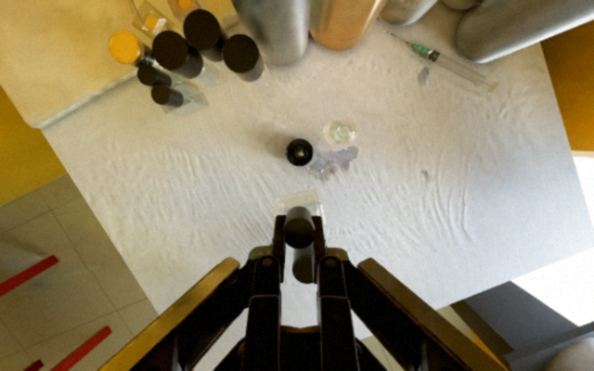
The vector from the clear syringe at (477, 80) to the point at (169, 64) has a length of 33.6 centimetres.
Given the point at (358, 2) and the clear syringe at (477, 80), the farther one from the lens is the clear syringe at (477, 80).
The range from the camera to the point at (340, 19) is 21.9 centimetres.
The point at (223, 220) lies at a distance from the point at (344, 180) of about 17.6 centimetres.
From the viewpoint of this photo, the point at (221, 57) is 24.1 centimetres away.
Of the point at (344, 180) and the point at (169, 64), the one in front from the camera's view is the point at (169, 64).
